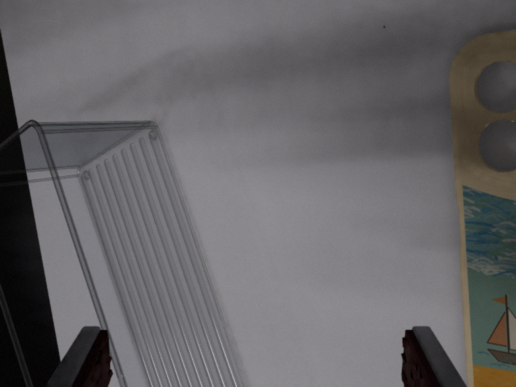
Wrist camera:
Q1. Which is nearer the gripper: point (483, 54), or point (492, 242)?
A1. point (492, 242)

Q2. tool tip to point (510, 329), distance please
(Unit: inches) A rough figure will do. Leave out the unit.
A2. 4

